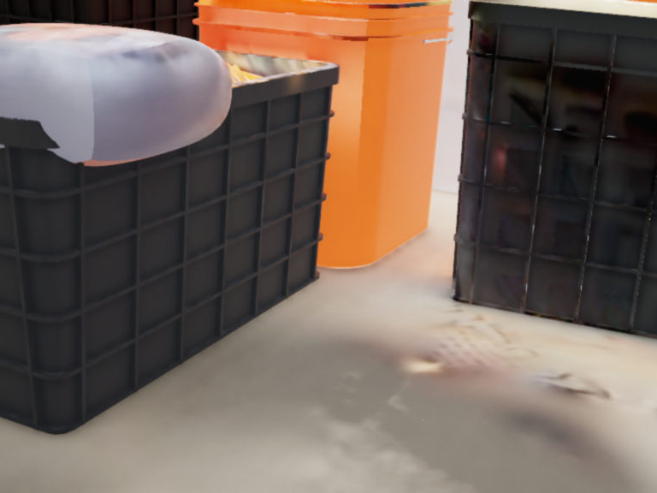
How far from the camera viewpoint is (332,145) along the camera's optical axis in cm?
113.1

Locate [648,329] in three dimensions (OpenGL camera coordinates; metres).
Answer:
(0.362, -0.093, -1.016)

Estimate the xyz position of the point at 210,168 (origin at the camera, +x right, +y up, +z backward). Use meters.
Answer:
(-0.114, 0.076, -0.880)

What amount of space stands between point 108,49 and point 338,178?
48.5cm

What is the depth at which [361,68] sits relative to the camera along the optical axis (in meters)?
1.099

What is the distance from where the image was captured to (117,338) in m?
0.809

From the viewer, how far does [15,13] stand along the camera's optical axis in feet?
4.342

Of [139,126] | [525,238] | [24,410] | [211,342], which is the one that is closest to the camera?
[139,126]

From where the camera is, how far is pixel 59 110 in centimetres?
66.6

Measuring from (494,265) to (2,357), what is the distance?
56.0 cm

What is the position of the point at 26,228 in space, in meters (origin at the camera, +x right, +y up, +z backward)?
(-0.235, 0.014, -0.711)

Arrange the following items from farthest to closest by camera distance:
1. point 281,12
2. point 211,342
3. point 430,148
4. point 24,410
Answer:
point 430,148 → point 281,12 → point 211,342 → point 24,410

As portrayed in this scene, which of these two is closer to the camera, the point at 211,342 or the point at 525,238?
the point at 211,342

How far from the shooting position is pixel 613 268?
39.60 inches

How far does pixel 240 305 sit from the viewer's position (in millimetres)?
996

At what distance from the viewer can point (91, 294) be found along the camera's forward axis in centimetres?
76.3

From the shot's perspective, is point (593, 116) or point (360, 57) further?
point (360, 57)

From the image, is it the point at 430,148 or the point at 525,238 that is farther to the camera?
the point at 430,148

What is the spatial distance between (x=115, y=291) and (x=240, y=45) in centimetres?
47.2

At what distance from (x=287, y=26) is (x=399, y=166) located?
0.795 ft

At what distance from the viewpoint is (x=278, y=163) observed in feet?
3.275

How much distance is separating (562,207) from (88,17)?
0.694 meters

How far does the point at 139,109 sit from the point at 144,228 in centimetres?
14.2
